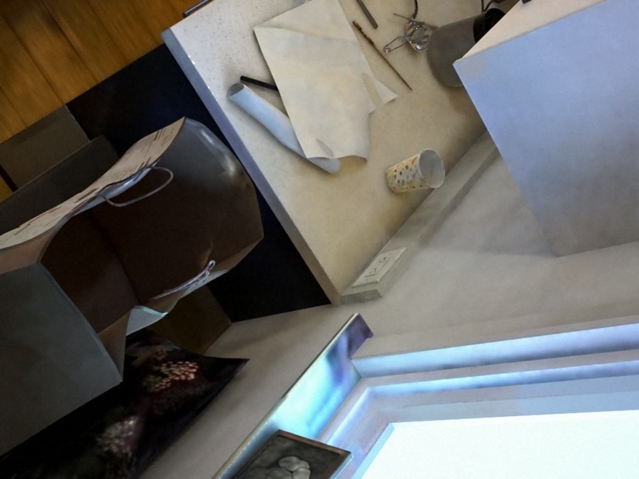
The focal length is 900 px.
- the speckled paper cup located at (418, 166) z distance from camera: 1.93 metres.
- the dark brown bag located at (139, 260) ↔ the white paper roll located at (243, 95) distance: 0.45 metres.
- the cream paper sheet located at (321, 47) observed depth: 1.95 metres.
- estimated depth of the dark brown bag located at (139, 260): 1.93 metres.
- camera range to the white paper roll located at (243, 95): 1.72 metres.
